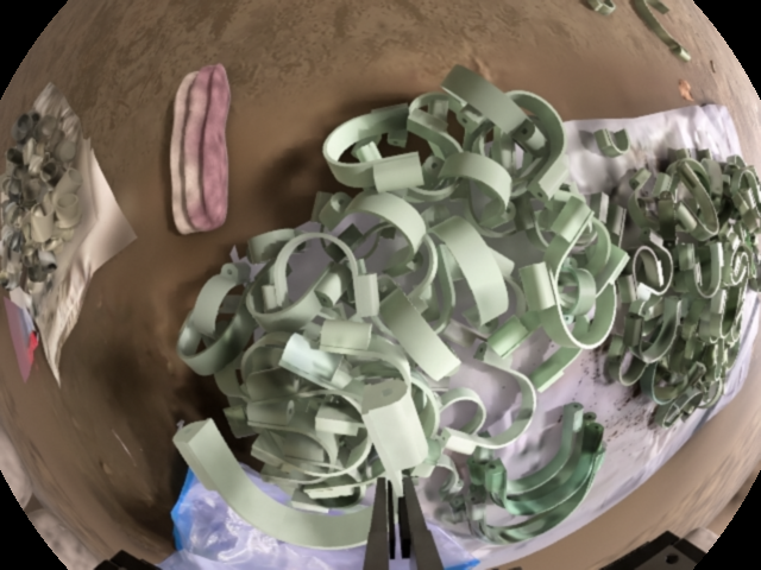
What forward advance puts the fingertips level with the green clip located at (x=554, y=168)?
A) 5.6 centimetres B) 2.9 centimetres C) 10.6 centimetres
B

Distance and direction, both horizontal and vertical, from the gripper's aim to the green clip located at (x=554, y=168)?
A) left: 11.4 centimetres, up: 18.5 centimetres B) right: 11.4 centimetres, up: 18.5 centimetres C) left: 11.4 centimetres, down: 18.5 centimetres D) right: 11.4 centimetres, down: 18.5 centimetres
B

